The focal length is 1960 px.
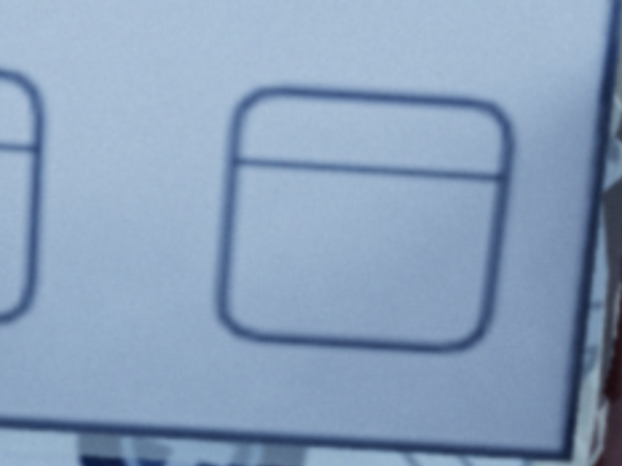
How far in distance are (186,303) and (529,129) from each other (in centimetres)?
1.4

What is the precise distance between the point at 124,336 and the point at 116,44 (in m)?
0.01

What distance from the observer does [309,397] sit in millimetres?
76

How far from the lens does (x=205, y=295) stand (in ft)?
0.24

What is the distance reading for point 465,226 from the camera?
74 millimetres

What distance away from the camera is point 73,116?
71mm

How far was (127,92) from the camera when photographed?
7.1 cm

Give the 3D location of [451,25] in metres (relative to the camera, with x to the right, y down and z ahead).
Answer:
(0.005, -0.007, 0.071)

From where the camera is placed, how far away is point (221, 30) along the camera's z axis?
0.07 meters

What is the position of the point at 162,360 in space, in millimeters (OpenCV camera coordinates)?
(-6, 5, 75)

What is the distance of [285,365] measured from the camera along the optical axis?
75 millimetres

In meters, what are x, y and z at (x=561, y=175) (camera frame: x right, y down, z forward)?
(0.009, -0.002, 0.073)

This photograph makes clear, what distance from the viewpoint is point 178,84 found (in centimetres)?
7.1

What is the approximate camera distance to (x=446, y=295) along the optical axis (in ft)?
0.24

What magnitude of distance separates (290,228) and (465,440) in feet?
0.04

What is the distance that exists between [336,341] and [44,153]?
1.3cm
